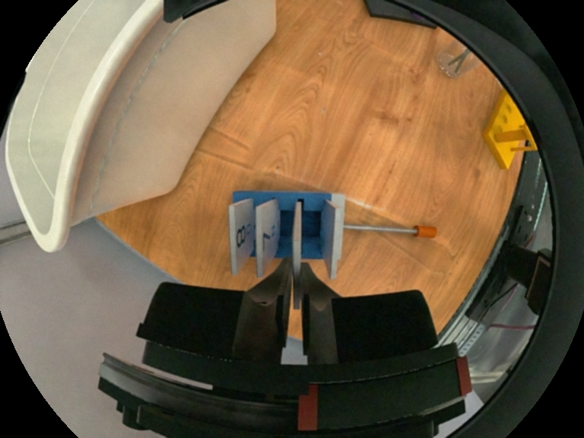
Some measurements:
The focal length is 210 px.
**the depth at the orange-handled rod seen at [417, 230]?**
229 millimeters

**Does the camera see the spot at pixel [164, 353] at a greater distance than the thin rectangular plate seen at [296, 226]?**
No

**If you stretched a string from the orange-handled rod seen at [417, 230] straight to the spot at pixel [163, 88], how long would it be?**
296 millimeters

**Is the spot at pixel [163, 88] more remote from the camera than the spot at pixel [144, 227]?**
No

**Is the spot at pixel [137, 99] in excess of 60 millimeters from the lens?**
Yes

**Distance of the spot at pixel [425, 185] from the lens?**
234 millimeters

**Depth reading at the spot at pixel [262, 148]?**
234 millimeters

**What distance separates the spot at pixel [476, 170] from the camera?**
225 millimeters

